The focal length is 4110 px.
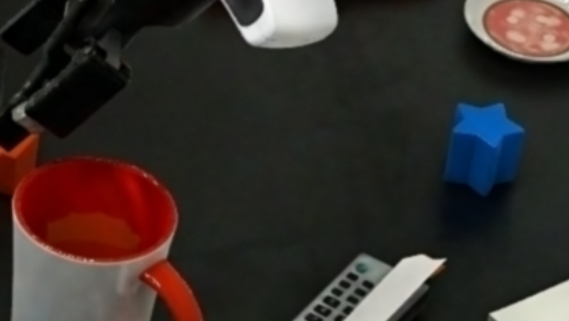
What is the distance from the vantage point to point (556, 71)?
2.585m

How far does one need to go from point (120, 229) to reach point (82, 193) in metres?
0.030

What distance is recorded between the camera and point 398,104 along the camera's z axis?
2537 mm

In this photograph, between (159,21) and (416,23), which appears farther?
(416,23)

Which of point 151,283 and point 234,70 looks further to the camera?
point 234,70

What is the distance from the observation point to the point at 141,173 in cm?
227.3

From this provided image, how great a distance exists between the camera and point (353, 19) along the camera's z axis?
259.8cm

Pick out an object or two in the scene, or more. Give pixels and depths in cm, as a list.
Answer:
- small dish (511, 21): 261.0 cm
- blue block (492, 155): 245.4 cm

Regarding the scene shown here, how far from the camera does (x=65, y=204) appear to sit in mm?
2288

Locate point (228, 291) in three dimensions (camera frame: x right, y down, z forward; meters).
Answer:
(-0.032, 0.076, 2.377)

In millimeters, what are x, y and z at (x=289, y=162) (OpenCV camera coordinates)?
(3, 1, 2478)

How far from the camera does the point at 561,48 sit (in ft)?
8.509

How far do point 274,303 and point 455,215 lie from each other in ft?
0.480

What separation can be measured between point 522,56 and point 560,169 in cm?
9.4

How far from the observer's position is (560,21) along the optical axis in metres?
2.617

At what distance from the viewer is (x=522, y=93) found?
2562mm

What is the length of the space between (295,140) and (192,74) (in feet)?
0.277
